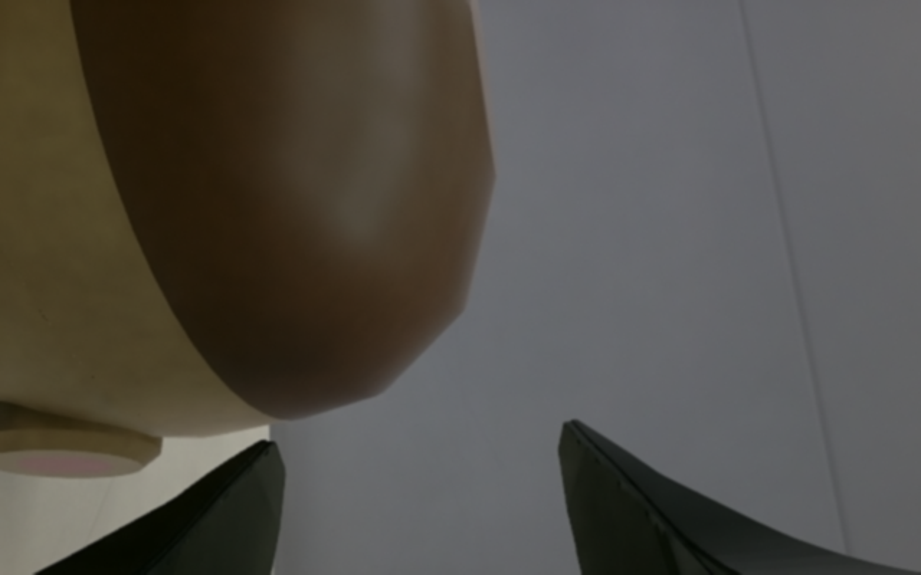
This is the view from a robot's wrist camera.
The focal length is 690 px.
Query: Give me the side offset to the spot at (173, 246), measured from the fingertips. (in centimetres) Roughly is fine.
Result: Left: 4 centimetres
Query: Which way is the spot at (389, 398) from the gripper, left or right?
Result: Left
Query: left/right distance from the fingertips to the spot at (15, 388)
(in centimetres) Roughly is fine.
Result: Left: 9 centimetres
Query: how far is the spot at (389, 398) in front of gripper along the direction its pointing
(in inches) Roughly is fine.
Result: 10 inches
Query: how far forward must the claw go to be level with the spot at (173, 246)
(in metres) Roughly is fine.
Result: 0.02 metres
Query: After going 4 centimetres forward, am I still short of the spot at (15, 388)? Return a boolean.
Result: False
